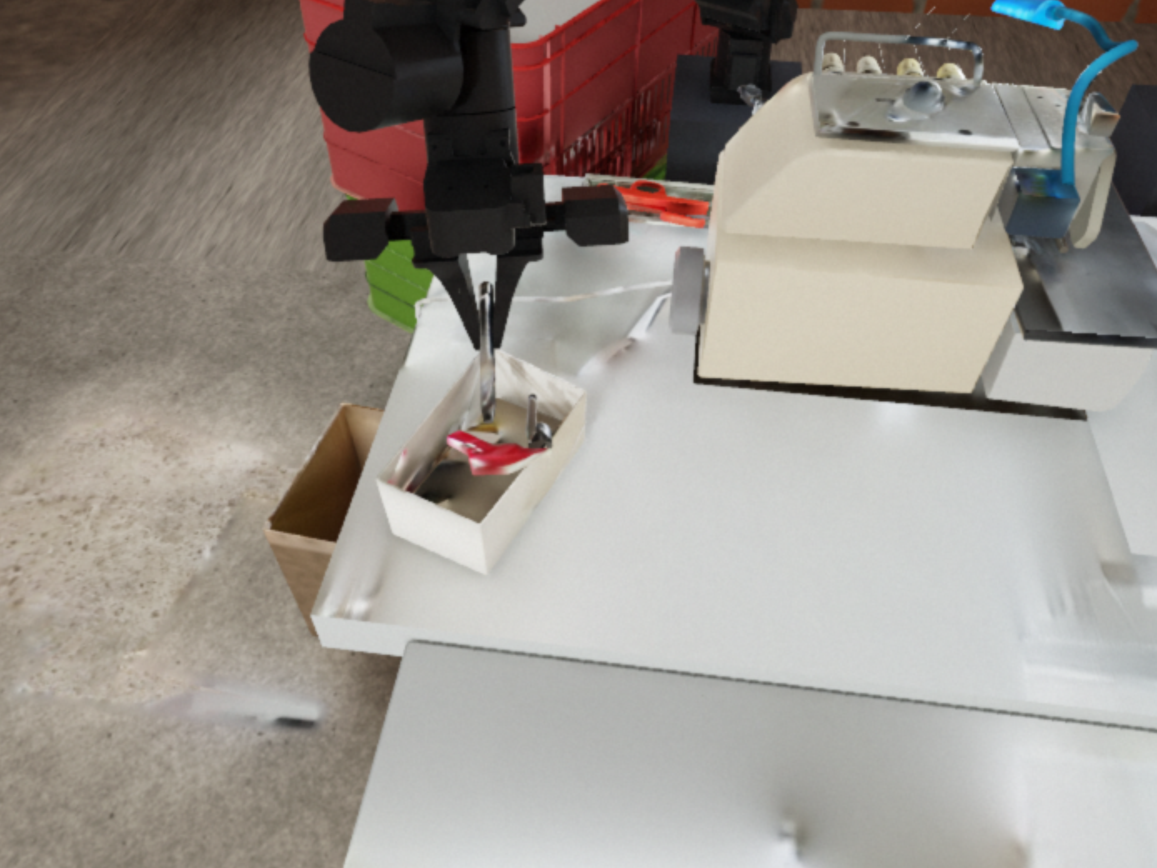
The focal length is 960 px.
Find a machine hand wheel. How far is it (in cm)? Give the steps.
Pixel: (692, 259)
Edges: (685, 334), (694, 246)
Apparent size = √((694 - 685)² + (334 - 246)²) = 88 px
Real size ≈ 6.4 cm
Distance from the camera = focal length · real size / apparent size = 960 · 6.4 / 88 = 69.8 cm
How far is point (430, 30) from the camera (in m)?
0.52
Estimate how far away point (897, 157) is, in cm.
60.3
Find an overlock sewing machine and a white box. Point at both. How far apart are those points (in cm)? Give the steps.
Overlock sewing machine: pixel (897, 237), depth ≈ 65.5 cm
White box: pixel (454, 465), depth ≈ 64.9 cm
Offset across the image ≈ 33.9 cm
Depth offset = 65.5 - 64.9 = 0.6 cm
Straight-line distance = √(offset across the image² + depth offset²) = √(33.9² + 0.6²) = 33.9 cm
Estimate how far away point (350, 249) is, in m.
0.58
